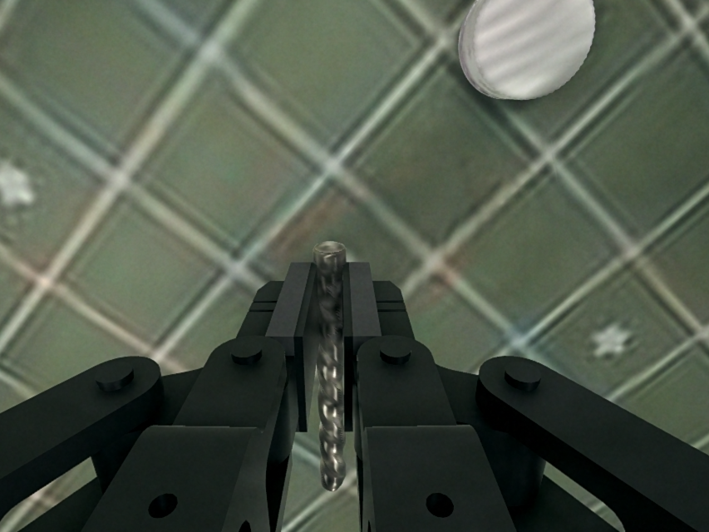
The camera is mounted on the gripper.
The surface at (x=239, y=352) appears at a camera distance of 66 millimetres.
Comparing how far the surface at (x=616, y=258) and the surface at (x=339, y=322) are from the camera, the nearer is the surface at (x=339, y=322).
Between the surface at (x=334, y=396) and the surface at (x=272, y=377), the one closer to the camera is the surface at (x=272, y=377).
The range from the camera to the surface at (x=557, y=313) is 160 millimetres.
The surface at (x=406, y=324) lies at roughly 87 millimetres from the camera.
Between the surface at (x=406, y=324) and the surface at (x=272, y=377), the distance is 33 millimetres.
